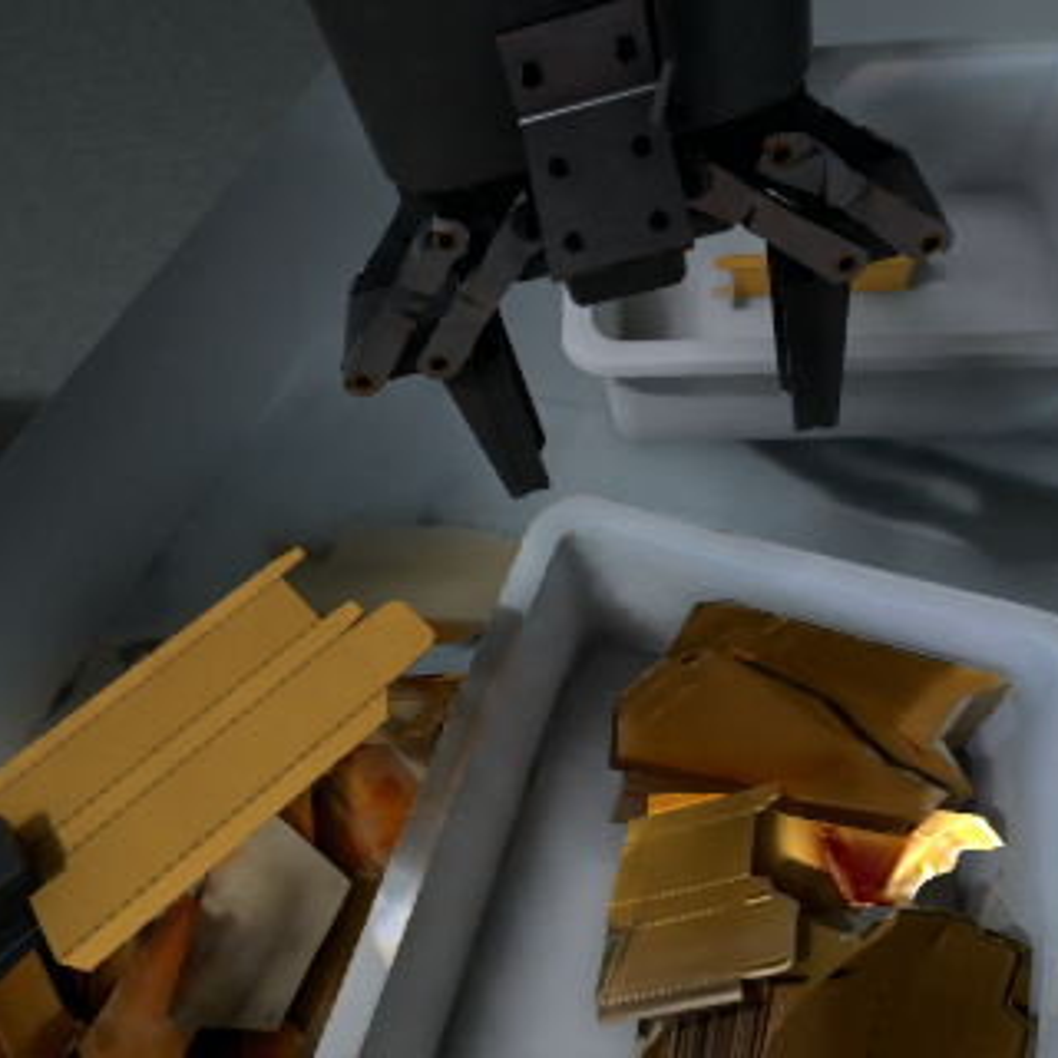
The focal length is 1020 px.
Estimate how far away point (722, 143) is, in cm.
21.9
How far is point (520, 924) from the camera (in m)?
0.44
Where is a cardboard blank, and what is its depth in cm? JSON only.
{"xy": [157, 831], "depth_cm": 27.0}
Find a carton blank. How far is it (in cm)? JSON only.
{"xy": [259, 950], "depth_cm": 41.6}
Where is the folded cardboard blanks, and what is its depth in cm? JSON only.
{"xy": [729, 752], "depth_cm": 41.0}
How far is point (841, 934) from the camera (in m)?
0.36
